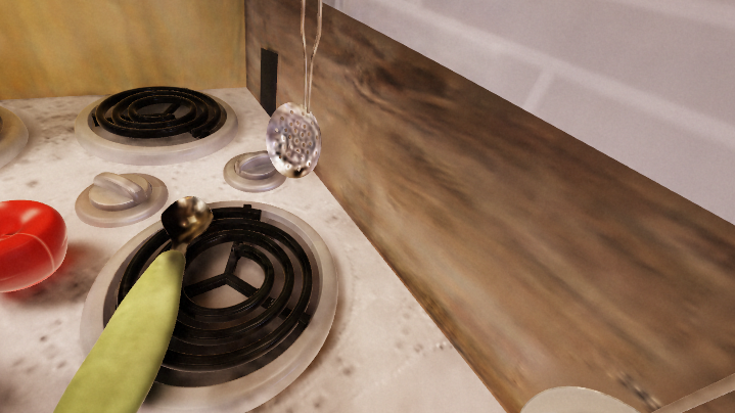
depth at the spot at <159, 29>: 289 millimeters
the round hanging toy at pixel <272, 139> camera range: 206 millimeters
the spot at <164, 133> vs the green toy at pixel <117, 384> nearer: The green toy at pixel <117, 384>
